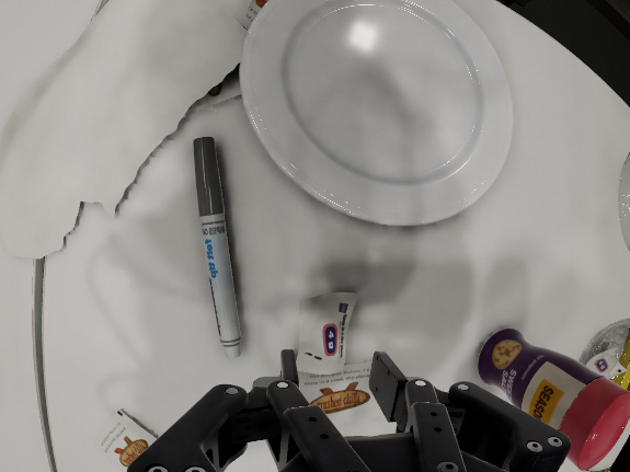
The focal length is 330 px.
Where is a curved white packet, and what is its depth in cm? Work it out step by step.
Location: (318, 357)
Edge pixels: (324, 374), (329, 292)
Apparent size = √((329 − 324)² + (374 − 292)²) = 82 px
Actual size ≈ 5.3 cm
Depth = focal length × actual size ÷ apparent size = 330 × 5.3 ÷ 82 = 21.3 cm
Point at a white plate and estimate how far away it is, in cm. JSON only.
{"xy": [354, 78], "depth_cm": 17.8}
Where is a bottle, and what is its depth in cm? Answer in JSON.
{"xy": [519, 370], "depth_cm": 16.4}
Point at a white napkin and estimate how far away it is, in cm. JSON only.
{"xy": [149, 82], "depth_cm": 17.4}
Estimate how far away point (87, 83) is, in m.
0.173
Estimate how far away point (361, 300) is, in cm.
20.5
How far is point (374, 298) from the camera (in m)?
0.205
